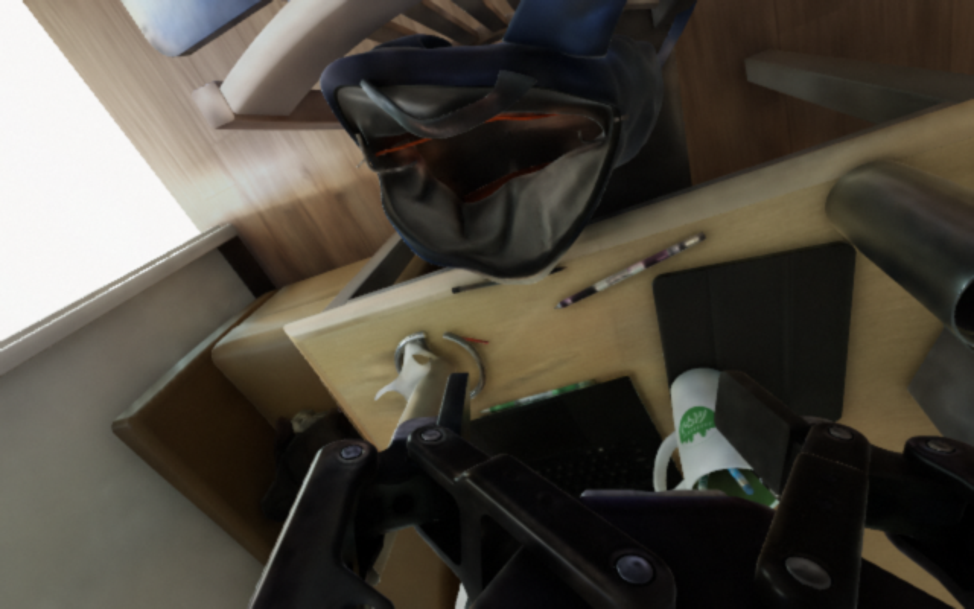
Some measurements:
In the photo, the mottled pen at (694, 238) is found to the right of the gripper.
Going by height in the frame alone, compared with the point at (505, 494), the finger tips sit higher.
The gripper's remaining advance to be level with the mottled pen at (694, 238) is 32cm.
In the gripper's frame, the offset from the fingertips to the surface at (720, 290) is 21cm right, 4cm down and 32cm forward.
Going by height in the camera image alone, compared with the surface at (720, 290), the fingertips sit lower.
